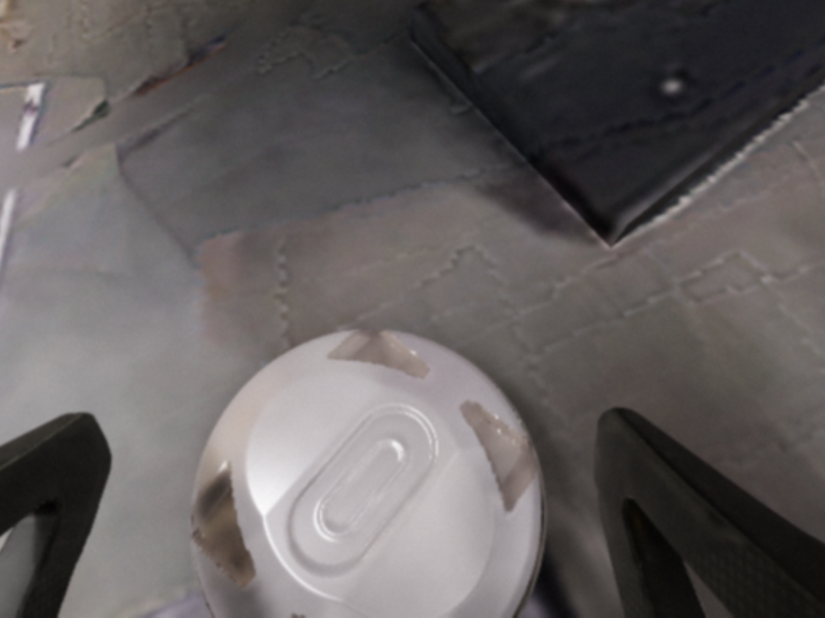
The surface at x=570, y=192: left or right of the hand?
Answer:
Right
What is the current distance between the fingertips and the surface at x=268, y=436?
Answer:
Approximately 0.024 meters
How far must the end effector move forward until its tips are level with the surface at x=570, y=192?
Answer:
Approximately 0.112 meters
